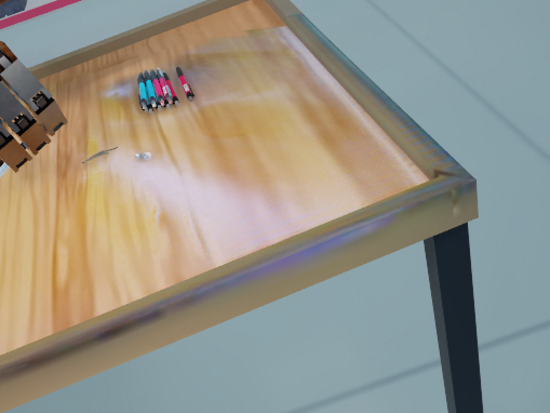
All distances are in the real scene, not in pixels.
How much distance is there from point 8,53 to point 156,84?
11.18 inches

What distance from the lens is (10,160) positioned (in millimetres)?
839

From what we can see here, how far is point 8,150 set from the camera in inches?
32.38

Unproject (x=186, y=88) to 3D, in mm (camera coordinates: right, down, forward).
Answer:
(-145, -192, 1013)

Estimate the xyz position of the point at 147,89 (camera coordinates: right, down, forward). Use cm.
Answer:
(-21.7, -19.8, 105.0)

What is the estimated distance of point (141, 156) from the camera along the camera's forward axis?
2.914ft

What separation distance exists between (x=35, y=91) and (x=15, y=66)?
0.039 metres

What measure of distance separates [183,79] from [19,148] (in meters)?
0.311

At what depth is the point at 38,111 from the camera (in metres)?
0.833

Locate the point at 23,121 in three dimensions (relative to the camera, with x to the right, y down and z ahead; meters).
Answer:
(-0.336, -0.113, 0.820)

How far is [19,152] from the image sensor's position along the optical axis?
84.4cm

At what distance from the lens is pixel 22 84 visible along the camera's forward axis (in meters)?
0.808

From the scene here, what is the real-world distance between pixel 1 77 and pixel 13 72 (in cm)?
1.7

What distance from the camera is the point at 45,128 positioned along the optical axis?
0.869 m

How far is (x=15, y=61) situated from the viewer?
2.627 ft

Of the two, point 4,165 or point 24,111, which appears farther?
point 4,165

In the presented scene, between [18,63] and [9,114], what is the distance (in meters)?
0.067

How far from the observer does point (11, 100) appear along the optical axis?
0.805 m

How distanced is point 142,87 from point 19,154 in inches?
10.54
